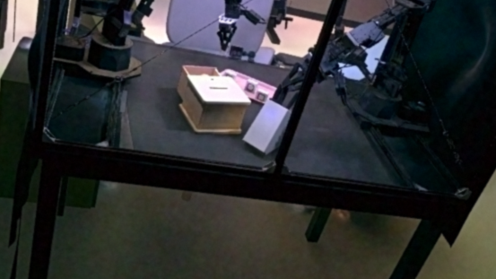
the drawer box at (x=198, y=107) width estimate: 0.21 metres
